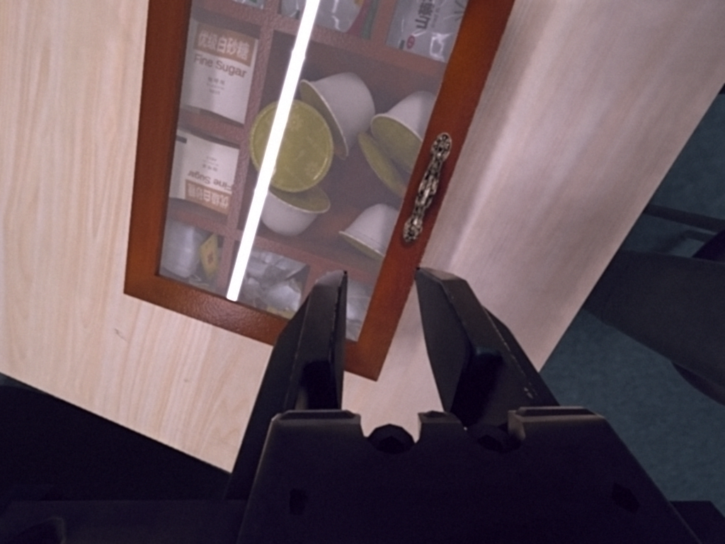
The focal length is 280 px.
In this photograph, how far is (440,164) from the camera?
0.498ft

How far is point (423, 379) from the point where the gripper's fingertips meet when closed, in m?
0.179

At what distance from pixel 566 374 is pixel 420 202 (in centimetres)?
101.8

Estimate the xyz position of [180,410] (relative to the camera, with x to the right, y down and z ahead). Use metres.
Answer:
(-0.194, 0.147, 0.293)

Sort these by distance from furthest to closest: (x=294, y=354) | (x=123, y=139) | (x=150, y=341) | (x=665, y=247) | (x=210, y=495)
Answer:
(x=210, y=495), (x=665, y=247), (x=150, y=341), (x=123, y=139), (x=294, y=354)

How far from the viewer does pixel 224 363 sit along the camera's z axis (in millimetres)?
273

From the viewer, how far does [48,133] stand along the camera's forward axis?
241 mm

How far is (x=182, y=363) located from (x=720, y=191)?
124.0 centimetres

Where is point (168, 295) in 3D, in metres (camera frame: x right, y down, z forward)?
(-0.136, 0.017, 0.193)

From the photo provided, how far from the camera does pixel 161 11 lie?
15.4 centimetres

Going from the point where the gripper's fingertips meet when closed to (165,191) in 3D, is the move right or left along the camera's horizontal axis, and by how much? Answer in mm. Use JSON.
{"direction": "left", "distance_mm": 136}

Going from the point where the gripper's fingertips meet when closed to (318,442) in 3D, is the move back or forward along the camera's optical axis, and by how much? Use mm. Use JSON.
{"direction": "back", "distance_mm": 83}

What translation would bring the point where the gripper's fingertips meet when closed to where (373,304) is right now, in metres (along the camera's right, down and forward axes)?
(-0.001, 0.020, 0.068)

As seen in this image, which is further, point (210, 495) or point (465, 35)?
point (210, 495)

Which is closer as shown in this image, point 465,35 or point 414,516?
point 414,516

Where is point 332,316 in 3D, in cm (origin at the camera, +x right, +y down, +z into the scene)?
(-0.7, 1.1, 6.7)

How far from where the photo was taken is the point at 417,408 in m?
0.259

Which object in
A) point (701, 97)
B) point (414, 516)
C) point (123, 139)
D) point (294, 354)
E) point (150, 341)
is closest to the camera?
point (414, 516)

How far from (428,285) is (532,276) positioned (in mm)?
176

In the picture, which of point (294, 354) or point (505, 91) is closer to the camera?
point (294, 354)

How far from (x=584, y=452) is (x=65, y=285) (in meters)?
0.402

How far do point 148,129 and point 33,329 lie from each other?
0.288 meters

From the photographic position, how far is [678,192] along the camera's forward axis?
2.397 feet

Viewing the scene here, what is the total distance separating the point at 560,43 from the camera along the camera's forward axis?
18.5 cm

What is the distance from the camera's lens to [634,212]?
0.202 metres

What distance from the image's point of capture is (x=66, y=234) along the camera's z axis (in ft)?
0.856

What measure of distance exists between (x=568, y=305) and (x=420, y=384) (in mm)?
141
